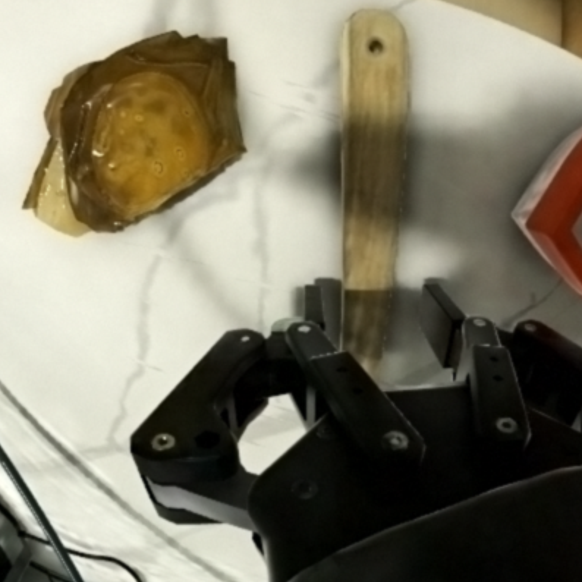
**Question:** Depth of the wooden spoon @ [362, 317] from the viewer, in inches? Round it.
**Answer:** 7

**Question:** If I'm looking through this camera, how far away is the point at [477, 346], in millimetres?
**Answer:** 98

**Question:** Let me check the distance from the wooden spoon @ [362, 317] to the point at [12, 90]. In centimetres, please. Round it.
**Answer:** 22

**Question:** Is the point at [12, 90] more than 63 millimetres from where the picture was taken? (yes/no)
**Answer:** yes

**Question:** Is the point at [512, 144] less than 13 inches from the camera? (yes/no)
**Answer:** yes

